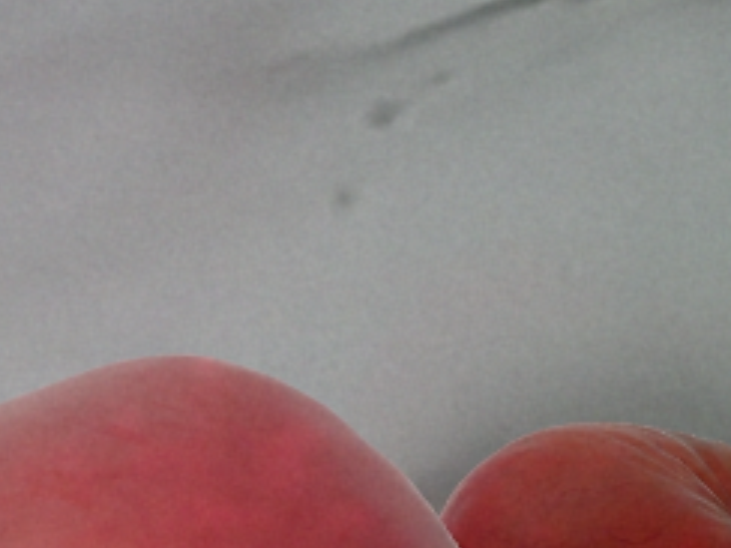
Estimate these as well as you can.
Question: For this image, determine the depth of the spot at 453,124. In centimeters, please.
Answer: around 24.2 cm

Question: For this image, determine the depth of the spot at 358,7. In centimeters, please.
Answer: around 23.6 cm

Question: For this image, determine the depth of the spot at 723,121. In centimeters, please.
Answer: around 24.5 cm

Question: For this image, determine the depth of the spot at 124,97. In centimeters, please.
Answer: around 23.7 cm

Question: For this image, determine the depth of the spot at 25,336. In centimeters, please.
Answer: around 24.6 cm

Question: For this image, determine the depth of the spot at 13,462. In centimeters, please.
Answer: around 11.2 cm

